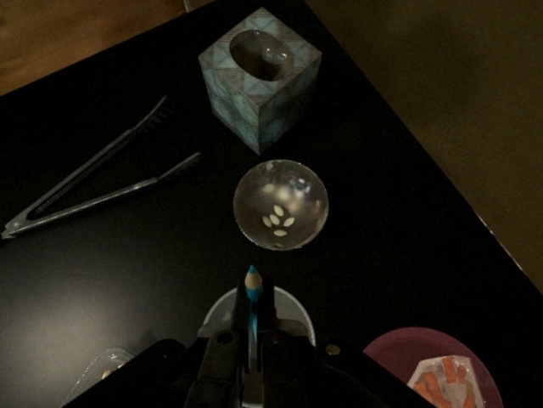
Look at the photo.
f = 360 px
Out of the shiny bowl located at (274, 189) and the tissue box located at (259, 86), the one further from the camera is the shiny bowl.
The shiny bowl located at (274, 189) is roughly 125 mm across.
The real-world width of the tissue box located at (259, 86) is close to 173 mm.
As the crow flies, the shiny bowl located at (274, 189) to the tissue box located at (259, 86) is 148 mm.
